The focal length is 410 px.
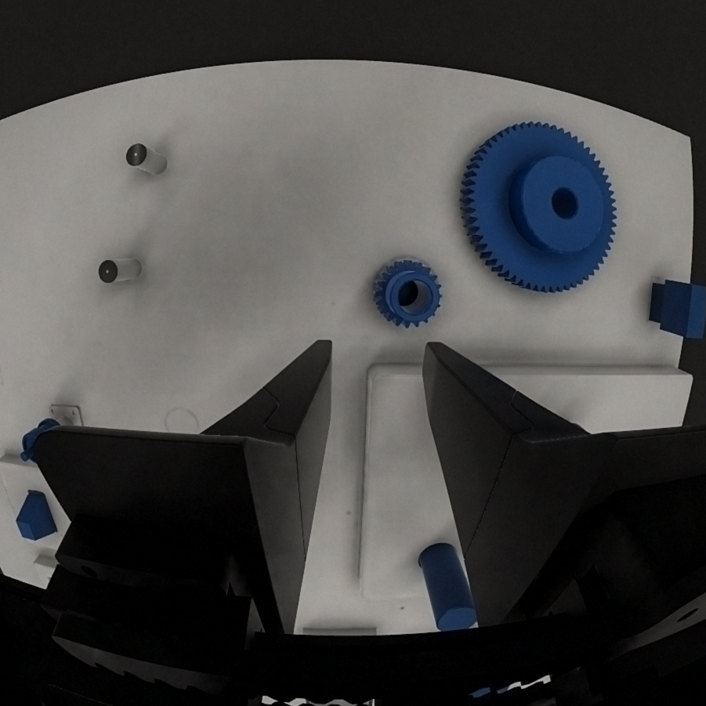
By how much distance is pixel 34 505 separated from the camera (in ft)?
0.459

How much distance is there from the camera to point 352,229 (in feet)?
0.448

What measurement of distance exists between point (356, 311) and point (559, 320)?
80 mm

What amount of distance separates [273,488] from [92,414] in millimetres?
140

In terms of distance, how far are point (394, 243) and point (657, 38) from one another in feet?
0.610

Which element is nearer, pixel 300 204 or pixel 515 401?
pixel 515 401

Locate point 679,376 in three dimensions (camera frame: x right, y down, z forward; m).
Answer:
(0.146, 0.009, 0.142)

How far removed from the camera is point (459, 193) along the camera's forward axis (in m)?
0.135

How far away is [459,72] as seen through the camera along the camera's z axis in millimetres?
124

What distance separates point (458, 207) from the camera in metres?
0.136

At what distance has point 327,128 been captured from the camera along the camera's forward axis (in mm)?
128

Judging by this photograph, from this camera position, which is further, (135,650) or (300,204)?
(300,204)

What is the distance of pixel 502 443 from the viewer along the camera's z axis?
0.066 m

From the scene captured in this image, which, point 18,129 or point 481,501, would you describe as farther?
point 18,129

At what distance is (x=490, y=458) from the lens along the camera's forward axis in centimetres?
7.1

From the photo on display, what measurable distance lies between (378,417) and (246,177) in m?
0.095

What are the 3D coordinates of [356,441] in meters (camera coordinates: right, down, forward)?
(0.002, 0.034, 0.155)
